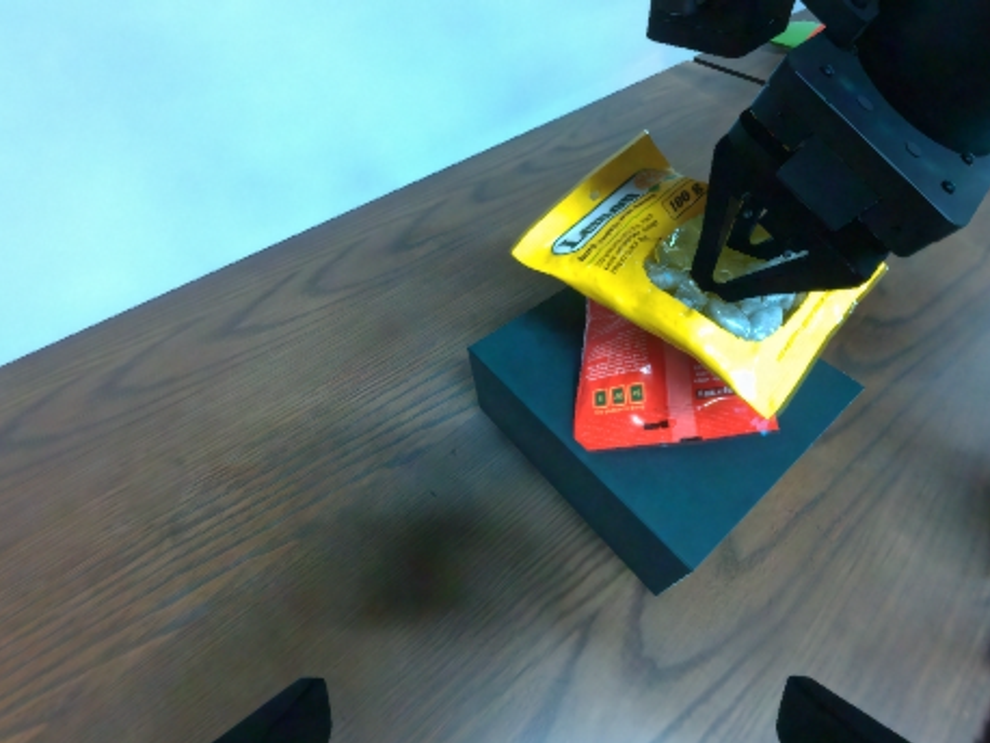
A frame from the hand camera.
> Would you need to slide right to line up with the yellow candy bag at pixel (597, 242)? Reply YES or NO.
YES
> Along the approach axis only, how far from the fingertips to the dark box at pixel (541, 361)? Round it. Tell me briefly.
Around 9 in to go.
> What's the along-axis gap between the gripper tips and the yellow candy bag at pixel (597, 242)? Round it. Tell me briefly.
The yellow candy bag at pixel (597, 242): 7 in.
